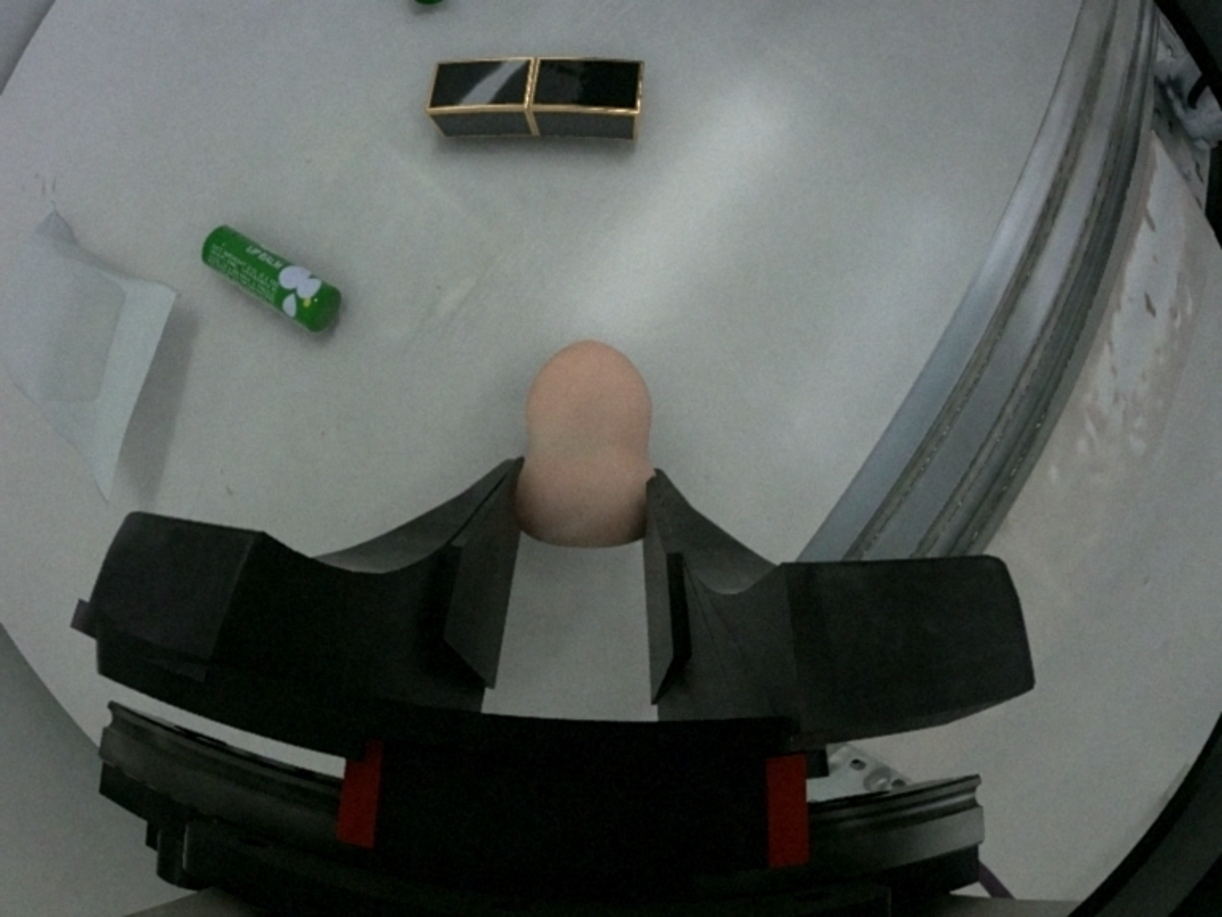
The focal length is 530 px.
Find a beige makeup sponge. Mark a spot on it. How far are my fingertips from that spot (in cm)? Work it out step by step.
Where the fingertips would meet: at (589, 458), depth ≈ 14.5 cm
Beige makeup sponge: at (578, 460), depth ≈ 12.6 cm
Ahead = object depth - fingertip depth = 12.6 - 14.5 = -1.9 cm
Right of the fingertips ≈ -0.2 cm
Down from the fingertips ≈ 0.1 cm
Total distance = √(ahead² + right² + down²) = √((-1.9)² + (-0.2)² + 0.1²) = 1.9 cm
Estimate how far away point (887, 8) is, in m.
0.154
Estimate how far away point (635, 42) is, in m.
0.162
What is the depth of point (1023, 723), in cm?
20.4
